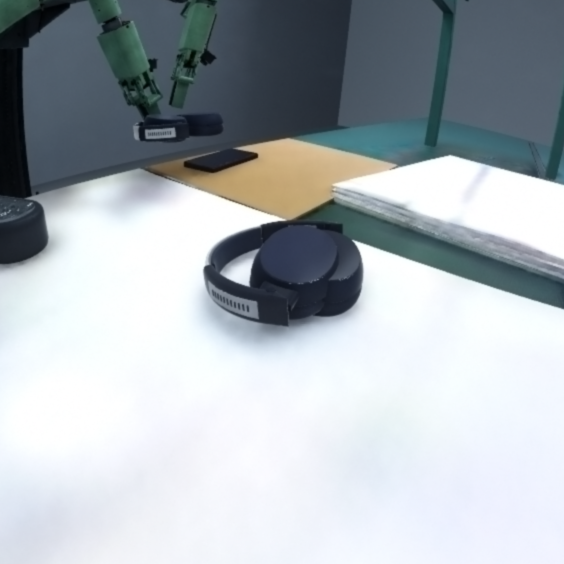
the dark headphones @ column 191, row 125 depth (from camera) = 590 millimeters
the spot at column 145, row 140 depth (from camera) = 543 millimeters
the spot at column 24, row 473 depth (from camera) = 159 millimeters
